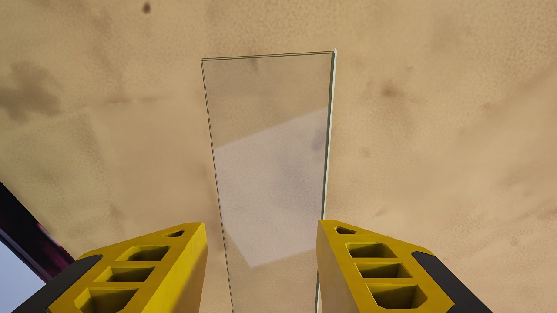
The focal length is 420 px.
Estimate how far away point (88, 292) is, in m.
0.089
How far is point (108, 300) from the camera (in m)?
0.091
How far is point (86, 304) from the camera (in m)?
0.088
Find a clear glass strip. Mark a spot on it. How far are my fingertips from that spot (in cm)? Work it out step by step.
Where the fingertips would meet: at (262, 237), depth ~ 13.7 cm
Clear glass strip: at (291, 133), depth ~ 19.1 cm
Ahead = object depth - fingertip depth = 19.1 - 13.7 = 5.4 cm
Right of the fingertips ~ 1.1 cm
Down from the fingertips ~ -3.7 cm
Distance = sqrt(ahead**2 + right**2 + down**2) = sqrt(5.4**2 + 1.1**2 + (-3.7)**2) = 6.6 cm
